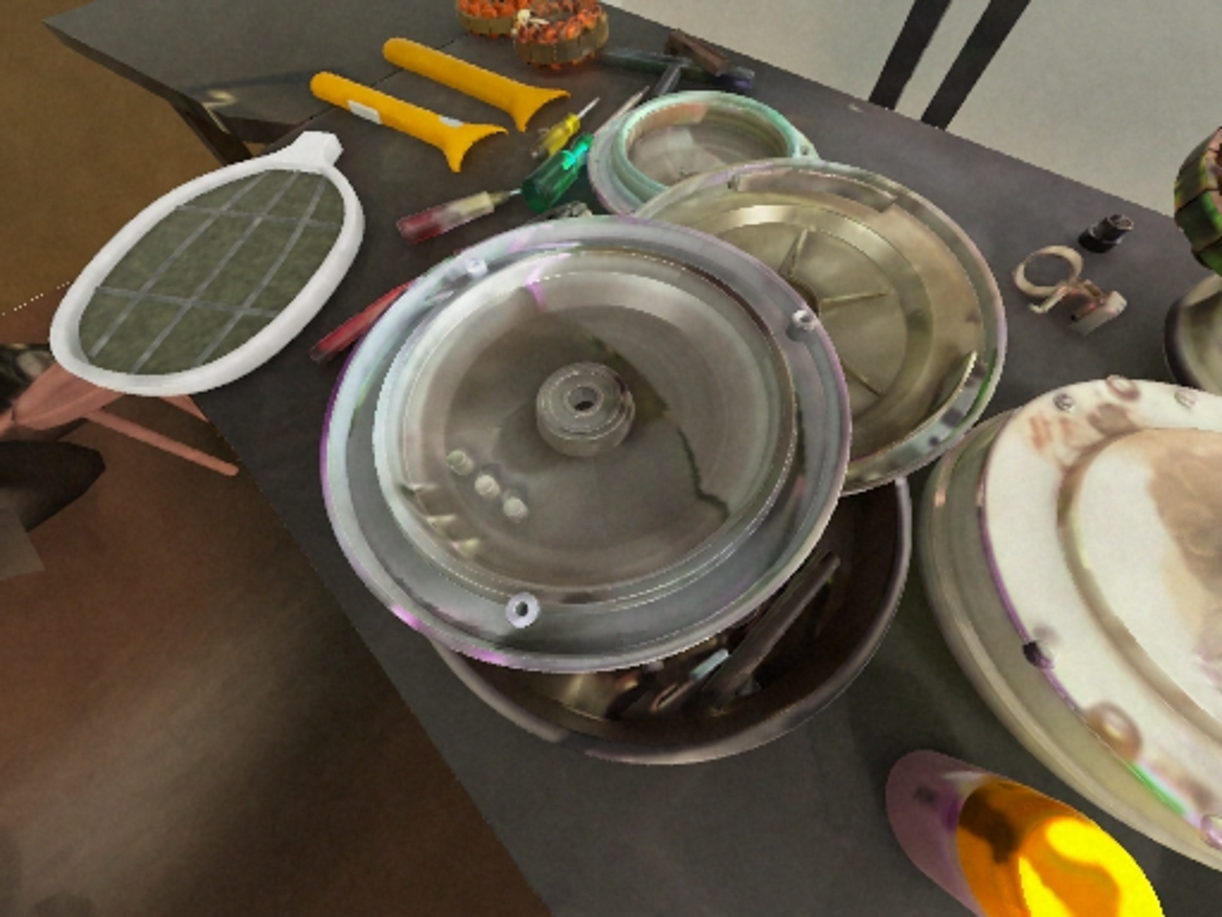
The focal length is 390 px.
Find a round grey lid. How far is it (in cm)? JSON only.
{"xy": [688, 404], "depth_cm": 16.6}
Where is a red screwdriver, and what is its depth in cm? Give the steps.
Pixel: (423, 230)
Edges: (401, 233), (519, 190)
Apparent size = sqrt((519 - 401)^2 + (233 - 190)^2) = 126 px
Actual size: about 11.1 cm
Distance = focal length * actual size / apparent size = 390 * 11.1 / 126 = 34.4 cm
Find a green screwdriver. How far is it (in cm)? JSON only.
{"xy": [535, 194], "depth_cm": 33.2}
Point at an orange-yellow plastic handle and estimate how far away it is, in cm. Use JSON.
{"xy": [452, 146], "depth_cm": 37.5}
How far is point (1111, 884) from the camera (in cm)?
12.0
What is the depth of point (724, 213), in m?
0.224
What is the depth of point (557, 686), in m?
0.169
